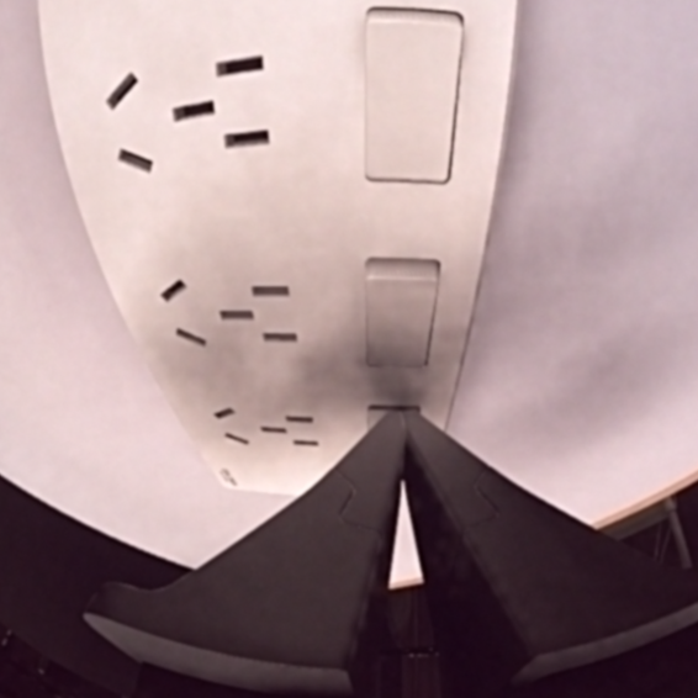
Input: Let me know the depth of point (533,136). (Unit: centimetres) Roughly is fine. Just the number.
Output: 7
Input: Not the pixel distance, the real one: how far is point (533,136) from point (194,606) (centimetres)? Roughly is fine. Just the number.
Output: 10
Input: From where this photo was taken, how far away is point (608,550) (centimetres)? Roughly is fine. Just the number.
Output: 3
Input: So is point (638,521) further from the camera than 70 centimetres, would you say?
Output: yes
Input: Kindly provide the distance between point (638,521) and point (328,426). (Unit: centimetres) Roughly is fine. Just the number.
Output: 163
